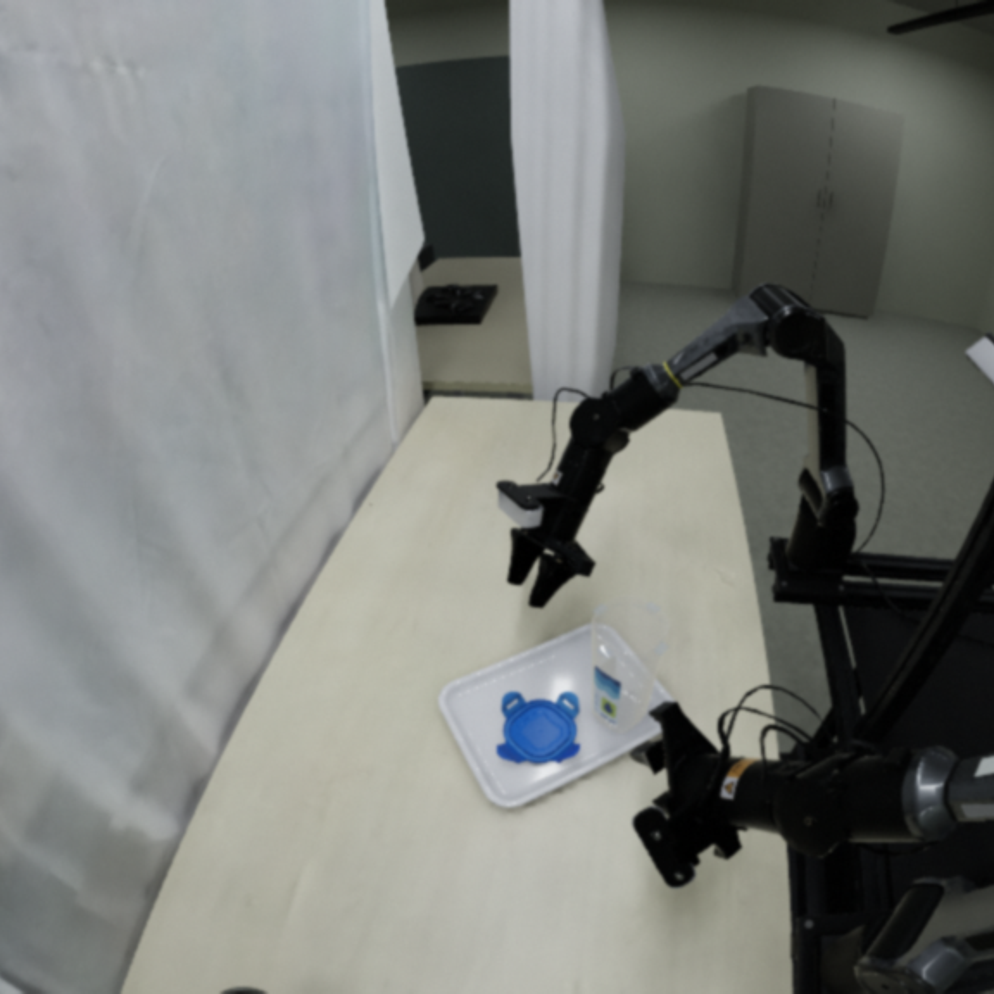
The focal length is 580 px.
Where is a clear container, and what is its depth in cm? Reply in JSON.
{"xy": [629, 637], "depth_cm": 64.9}
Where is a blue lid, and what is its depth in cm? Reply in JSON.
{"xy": [541, 732], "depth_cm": 65.4}
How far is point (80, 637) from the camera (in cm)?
39.8
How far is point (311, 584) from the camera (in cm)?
87.0
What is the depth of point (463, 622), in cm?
80.4
